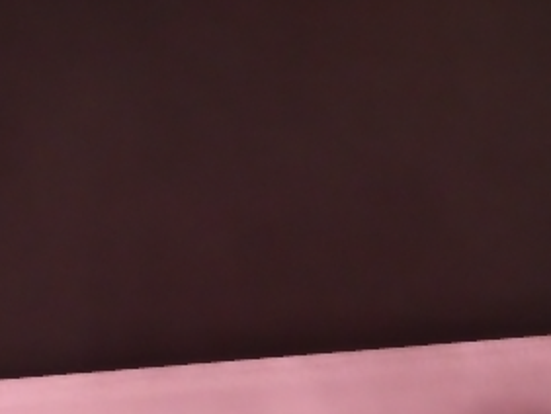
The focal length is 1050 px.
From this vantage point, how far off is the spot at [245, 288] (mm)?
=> It's 231 millimeters away.
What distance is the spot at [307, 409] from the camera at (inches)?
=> Around 8.6 inches.
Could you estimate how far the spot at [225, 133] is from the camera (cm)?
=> 23.8 centimeters.
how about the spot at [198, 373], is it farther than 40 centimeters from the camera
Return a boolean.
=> False
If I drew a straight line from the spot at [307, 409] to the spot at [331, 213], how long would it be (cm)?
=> I get 4.4 centimeters.
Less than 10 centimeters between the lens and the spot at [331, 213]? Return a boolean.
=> False
